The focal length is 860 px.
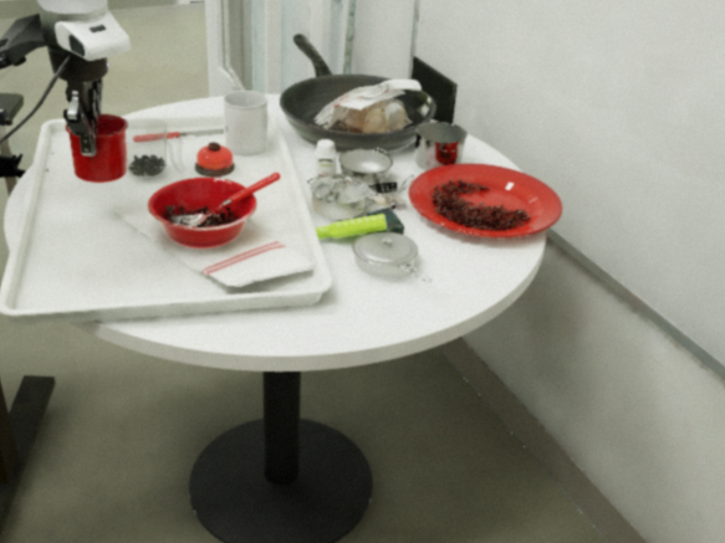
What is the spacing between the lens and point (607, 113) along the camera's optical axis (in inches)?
60.22

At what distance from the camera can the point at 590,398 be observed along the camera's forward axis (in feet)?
5.755

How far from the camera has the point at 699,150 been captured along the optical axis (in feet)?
4.452

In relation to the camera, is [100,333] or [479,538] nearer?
[100,333]

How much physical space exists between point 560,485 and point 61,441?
1134mm

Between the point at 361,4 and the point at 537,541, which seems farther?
the point at 361,4

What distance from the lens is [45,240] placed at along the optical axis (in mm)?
1305

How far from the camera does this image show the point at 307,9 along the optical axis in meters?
2.626

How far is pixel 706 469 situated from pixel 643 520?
0.781ft

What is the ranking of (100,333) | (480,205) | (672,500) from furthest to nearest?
(672,500), (480,205), (100,333)

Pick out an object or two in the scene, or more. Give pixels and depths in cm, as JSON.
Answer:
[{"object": "clear cup", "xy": [152, 159], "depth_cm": 146.5}, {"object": "orange round timer", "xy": [221, 162], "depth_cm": 150.3}, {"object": "white napkin", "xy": [244, 259], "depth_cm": 126.7}, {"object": "red mug", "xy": [102, 162], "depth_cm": 127.4}, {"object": "steel cup", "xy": [438, 149], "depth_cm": 154.3}, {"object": "steel bowl", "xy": [377, 167], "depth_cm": 155.4}]

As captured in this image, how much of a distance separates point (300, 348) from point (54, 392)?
47.00 inches

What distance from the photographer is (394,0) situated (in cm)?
216.0

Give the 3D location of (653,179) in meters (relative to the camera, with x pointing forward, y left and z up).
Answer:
(1.460, -0.493, 0.156)

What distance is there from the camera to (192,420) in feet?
6.673

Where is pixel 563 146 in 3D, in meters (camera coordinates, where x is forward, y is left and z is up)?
(1.657, -0.388, 0.242)

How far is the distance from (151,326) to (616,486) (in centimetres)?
105.2

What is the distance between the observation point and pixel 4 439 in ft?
5.655
